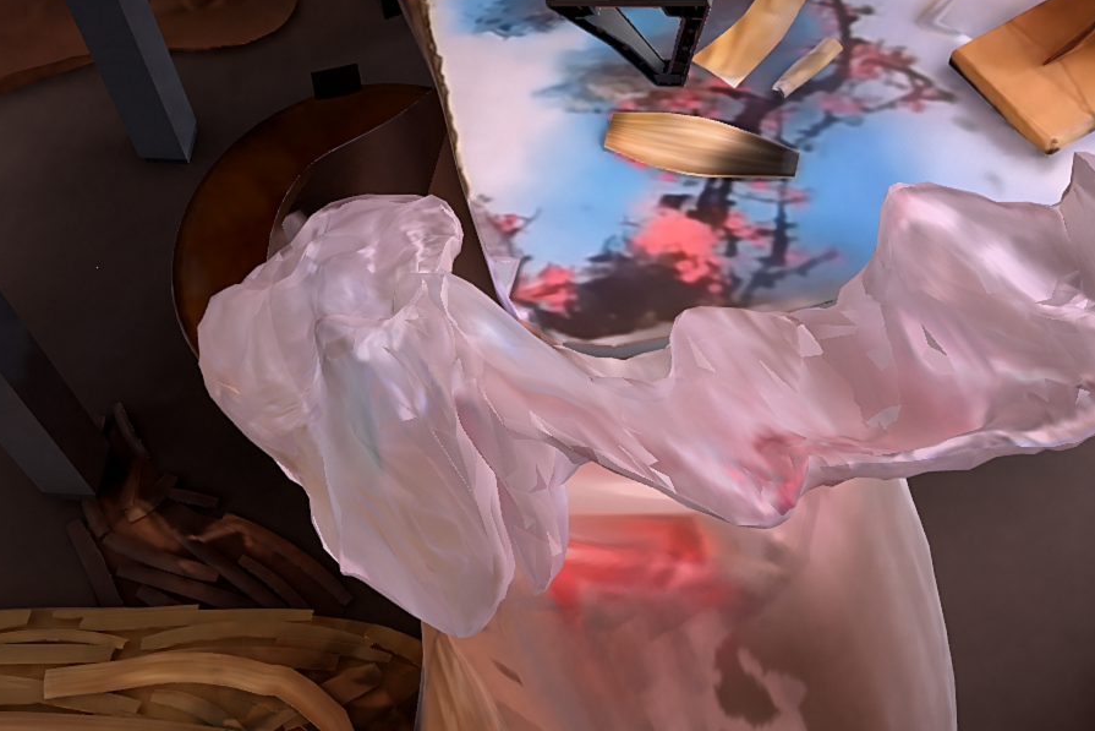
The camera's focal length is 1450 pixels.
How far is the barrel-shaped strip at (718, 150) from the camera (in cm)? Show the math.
True size ≈ 9.2 cm
Edges: (608, 128), (796, 166)
Size in the image = √((796 - 608)² + (166 - 128)²) = 192 px
Distance = focal length · true size / size in the image = 1450 · 9.2 / 192 = 69.5 cm
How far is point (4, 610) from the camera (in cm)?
104.2
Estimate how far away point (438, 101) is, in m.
0.736
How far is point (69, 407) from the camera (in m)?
1.037
